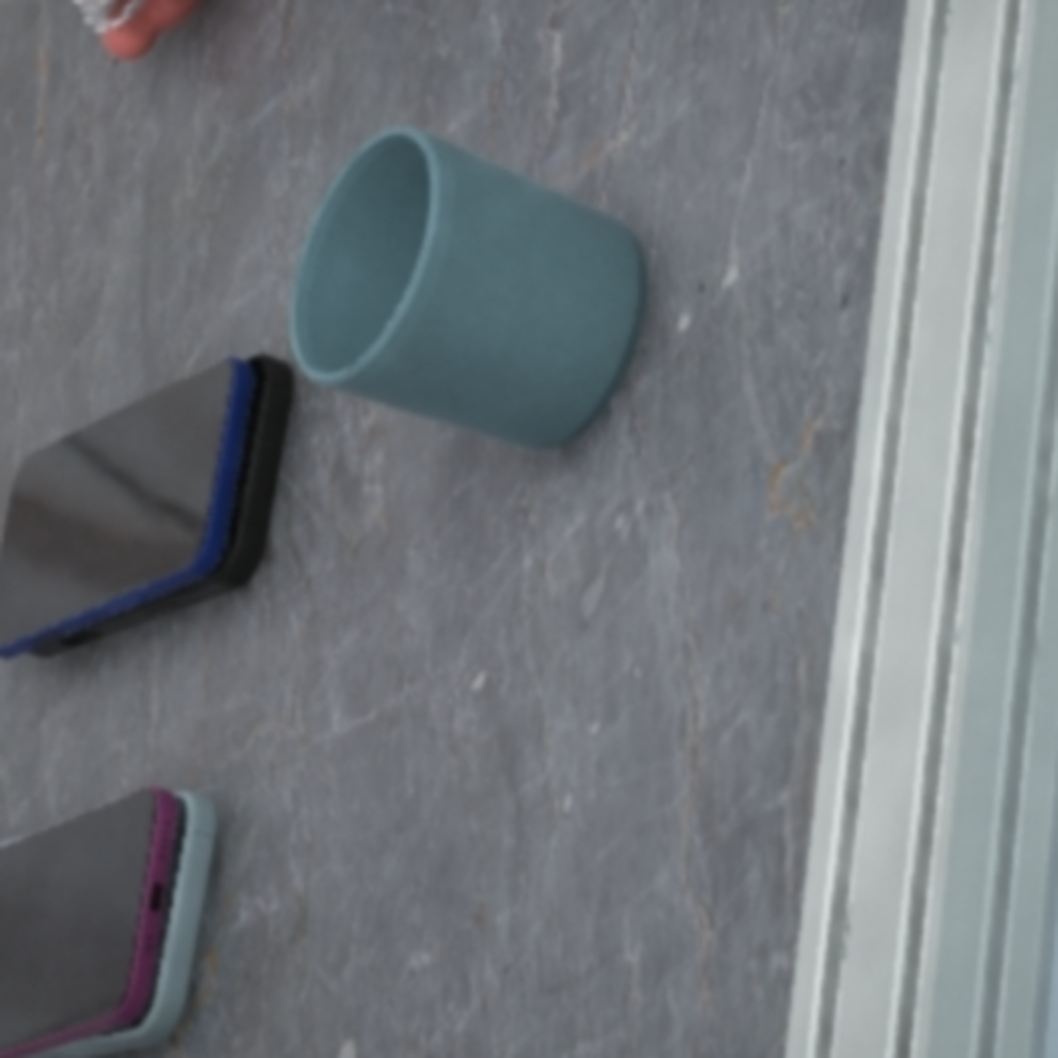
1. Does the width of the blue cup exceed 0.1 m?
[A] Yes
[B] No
B
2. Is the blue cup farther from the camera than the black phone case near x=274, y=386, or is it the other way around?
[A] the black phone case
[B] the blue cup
A
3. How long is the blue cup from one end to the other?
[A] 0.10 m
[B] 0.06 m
A
